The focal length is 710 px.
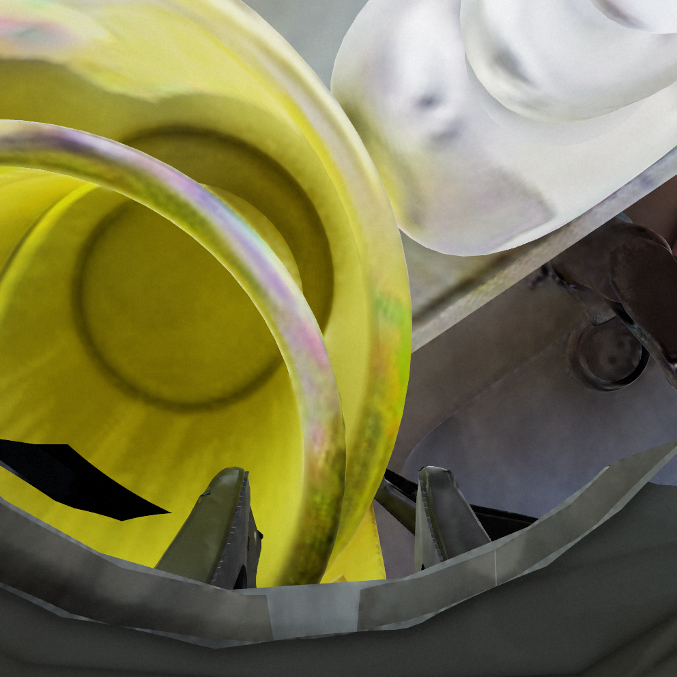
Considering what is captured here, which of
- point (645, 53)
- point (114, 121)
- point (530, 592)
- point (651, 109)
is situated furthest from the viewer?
point (114, 121)

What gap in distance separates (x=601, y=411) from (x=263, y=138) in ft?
1.562

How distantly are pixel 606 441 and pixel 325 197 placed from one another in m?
0.504

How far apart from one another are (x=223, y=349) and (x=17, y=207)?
0.095 m

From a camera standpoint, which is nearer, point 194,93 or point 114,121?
point 194,93

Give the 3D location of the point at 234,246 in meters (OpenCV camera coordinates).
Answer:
(-0.016, -0.014, 0.111)

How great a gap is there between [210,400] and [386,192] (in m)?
0.145

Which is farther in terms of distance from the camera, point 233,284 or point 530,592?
point 233,284

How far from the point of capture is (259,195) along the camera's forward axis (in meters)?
0.244

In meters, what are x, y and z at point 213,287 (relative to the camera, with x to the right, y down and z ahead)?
(-0.043, -0.018, 0.248)

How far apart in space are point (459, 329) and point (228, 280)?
226mm

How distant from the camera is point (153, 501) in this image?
19.7 centimetres

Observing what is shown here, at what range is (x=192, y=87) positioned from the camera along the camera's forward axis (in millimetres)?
183

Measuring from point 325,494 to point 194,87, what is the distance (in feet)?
0.378

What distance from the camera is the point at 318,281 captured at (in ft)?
0.818

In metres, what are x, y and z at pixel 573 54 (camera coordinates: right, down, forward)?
(0.029, -0.035, 0.087)

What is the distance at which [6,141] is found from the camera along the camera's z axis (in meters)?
0.109

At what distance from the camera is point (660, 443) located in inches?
23.22

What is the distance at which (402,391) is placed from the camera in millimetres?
131

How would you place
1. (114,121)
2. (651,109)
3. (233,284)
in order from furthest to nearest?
(233,284)
(114,121)
(651,109)

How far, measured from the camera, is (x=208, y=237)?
11.1 centimetres

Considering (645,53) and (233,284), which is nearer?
(645,53)

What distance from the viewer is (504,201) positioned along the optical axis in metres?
0.120
